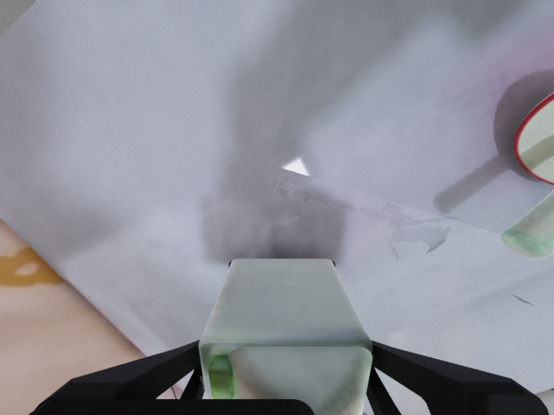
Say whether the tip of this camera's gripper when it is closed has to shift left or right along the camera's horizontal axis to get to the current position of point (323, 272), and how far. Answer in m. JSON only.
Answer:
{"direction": "right", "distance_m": 0.031}

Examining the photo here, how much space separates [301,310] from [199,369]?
0.063 meters

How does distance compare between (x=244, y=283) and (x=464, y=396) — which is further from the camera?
(x=244, y=283)

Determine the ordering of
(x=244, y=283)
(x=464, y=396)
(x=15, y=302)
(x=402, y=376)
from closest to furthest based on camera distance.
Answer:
(x=464, y=396) → (x=402, y=376) → (x=244, y=283) → (x=15, y=302)

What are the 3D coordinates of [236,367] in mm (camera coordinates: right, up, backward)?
(-18, -72, -90)

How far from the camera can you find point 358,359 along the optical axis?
0.294ft

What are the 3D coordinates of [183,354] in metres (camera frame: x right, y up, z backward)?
(-0.040, -0.063, -0.085)

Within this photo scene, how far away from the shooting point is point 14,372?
16.4 cm

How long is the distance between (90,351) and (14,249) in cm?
12.9

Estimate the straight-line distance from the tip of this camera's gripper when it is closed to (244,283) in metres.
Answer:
0.045

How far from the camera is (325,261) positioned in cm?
16.5

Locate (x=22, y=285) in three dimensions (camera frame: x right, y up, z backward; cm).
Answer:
(-24.4, -7.5, -19.2)

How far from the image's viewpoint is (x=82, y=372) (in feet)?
0.652

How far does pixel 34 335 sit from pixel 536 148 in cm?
45.7

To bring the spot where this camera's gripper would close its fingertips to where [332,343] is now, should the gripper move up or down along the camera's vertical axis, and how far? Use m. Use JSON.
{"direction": "up", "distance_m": 0.021}

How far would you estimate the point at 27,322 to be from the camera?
0.184 meters

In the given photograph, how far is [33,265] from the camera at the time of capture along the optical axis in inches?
8.09

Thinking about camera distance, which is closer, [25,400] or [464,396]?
[464,396]

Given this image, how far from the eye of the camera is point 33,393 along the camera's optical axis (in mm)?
167

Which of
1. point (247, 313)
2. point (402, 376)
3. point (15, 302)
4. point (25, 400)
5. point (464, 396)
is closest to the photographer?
point (464, 396)

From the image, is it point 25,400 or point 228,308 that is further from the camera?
point 25,400

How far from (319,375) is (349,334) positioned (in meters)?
0.024

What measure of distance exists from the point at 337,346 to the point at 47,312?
10.96 inches

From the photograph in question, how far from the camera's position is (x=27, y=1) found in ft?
2.475

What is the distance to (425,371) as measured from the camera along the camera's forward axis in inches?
2.60

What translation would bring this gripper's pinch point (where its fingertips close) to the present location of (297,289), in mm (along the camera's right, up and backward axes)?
(9, 32, -7)

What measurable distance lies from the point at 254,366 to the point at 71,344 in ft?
0.785
